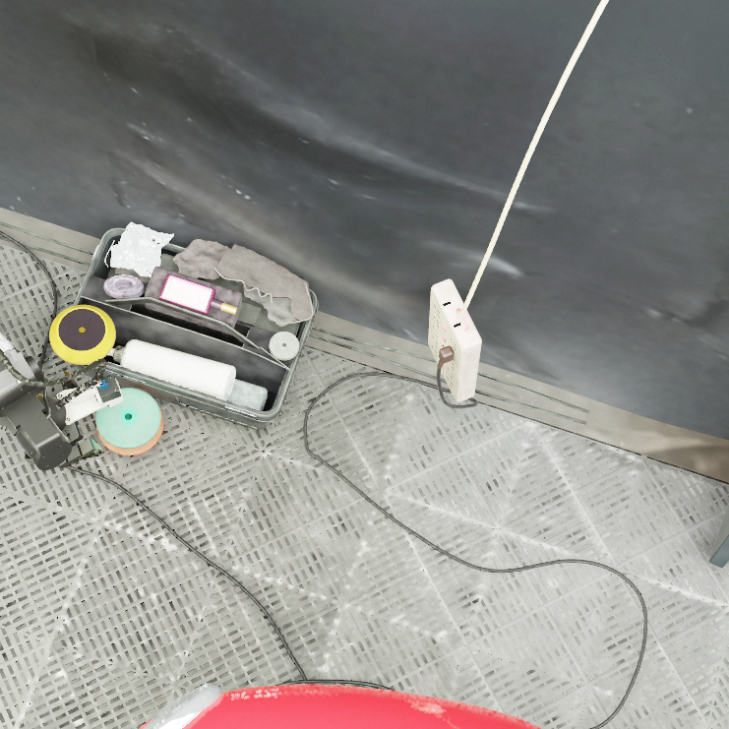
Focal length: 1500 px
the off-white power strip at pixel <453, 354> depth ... 7.1 ft
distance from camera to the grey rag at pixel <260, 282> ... 7.8 ft
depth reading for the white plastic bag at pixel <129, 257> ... 7.9 ft
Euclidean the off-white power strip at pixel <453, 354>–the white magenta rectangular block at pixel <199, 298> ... 1.4 ft
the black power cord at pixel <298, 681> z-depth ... 7.4 ft
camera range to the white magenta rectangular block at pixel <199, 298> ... 7.6 ft
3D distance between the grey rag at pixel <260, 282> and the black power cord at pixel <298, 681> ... 2.0 ft
